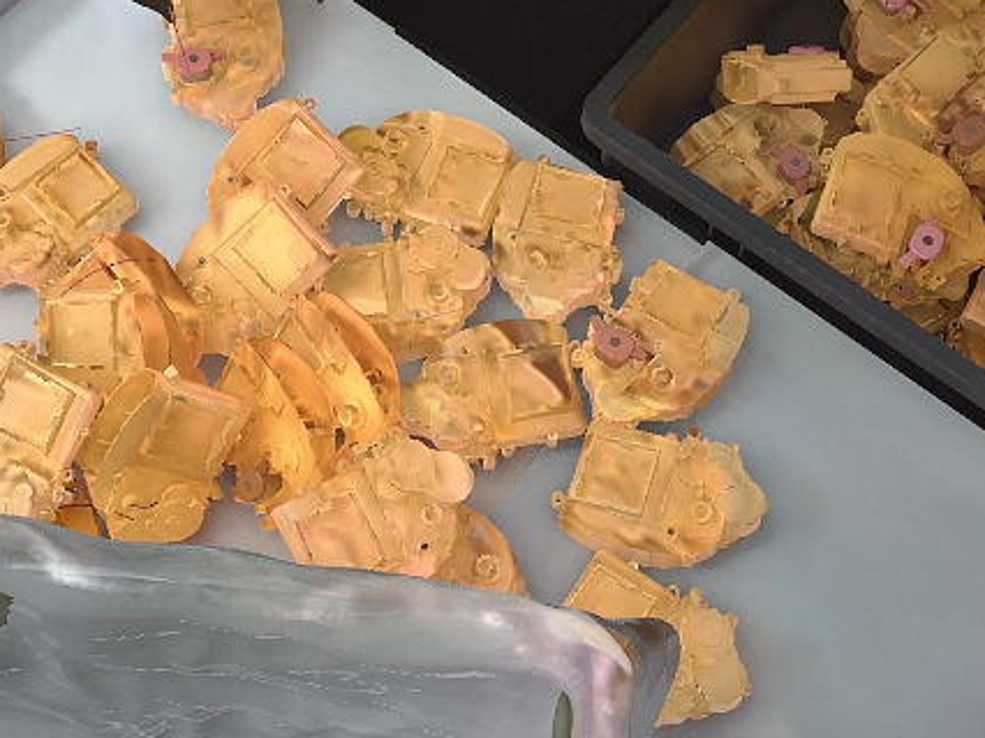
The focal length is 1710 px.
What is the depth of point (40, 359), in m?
0.93
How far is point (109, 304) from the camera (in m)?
0.90
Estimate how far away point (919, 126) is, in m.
1.03
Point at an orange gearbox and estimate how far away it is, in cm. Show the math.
Pixel: (232, 26)
Opposite edges: (164, 52), (284, 47)
Apparent size = √((284 - 164)² + (52 - 47)²) = 120 px
True size ≈ 7.7 cm
Depth = focal length · true size / apparent size = 1710 · 7.7 / 120 = 109.7 cm
